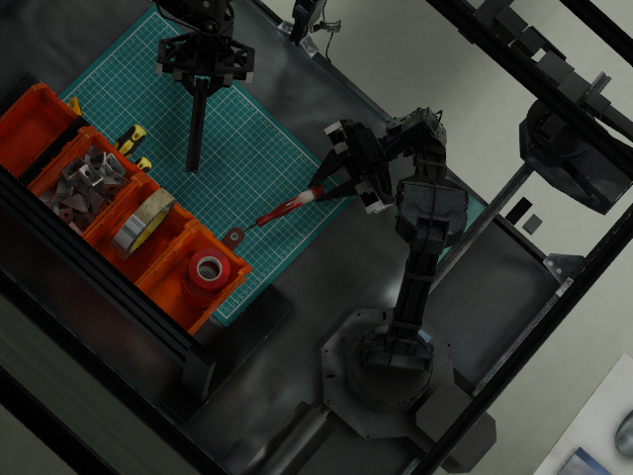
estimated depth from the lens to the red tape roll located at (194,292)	367 centimetres
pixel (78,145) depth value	370 centimetres
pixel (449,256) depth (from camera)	398 centimetres
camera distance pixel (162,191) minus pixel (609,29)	62 centimetres
